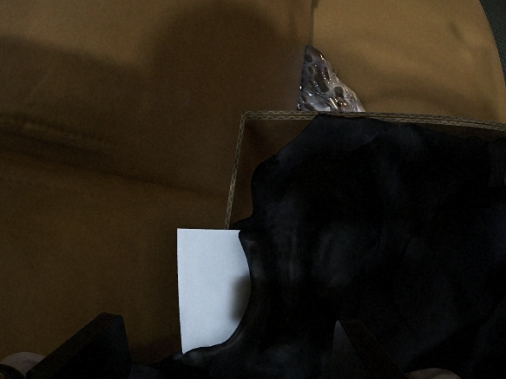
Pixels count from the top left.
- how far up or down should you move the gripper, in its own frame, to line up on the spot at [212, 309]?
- 2.4 cm down
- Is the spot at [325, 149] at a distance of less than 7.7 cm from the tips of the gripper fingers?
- no
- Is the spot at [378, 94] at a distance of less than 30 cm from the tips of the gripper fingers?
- no
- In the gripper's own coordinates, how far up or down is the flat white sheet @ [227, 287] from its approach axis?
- 1.2 cm down
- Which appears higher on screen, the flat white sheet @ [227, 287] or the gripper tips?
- the flat white sheet @ [227, 287]
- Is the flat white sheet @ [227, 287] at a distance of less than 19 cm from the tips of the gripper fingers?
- yes
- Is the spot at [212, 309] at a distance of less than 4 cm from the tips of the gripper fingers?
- no
